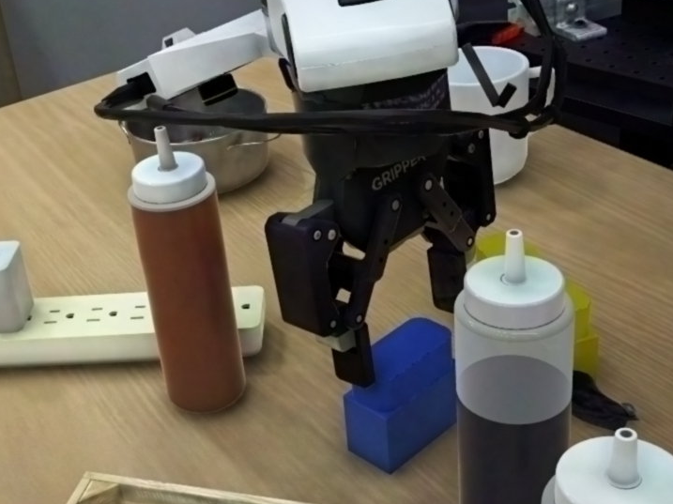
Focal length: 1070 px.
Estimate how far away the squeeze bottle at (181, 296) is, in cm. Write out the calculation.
True size ~ 4.8 cm
Edge pixels: (148, 302), (231, 288)
Size in pixels = sqrt((231 - 148)**2 + (302 - 288)**2) = 84 px
Depth = focal length * true size / size in pixels = 1070 * 4.8 / 84 = 61.1 cm
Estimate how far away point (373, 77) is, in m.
0.416
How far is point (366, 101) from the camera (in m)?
0.473
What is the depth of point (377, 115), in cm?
38.2
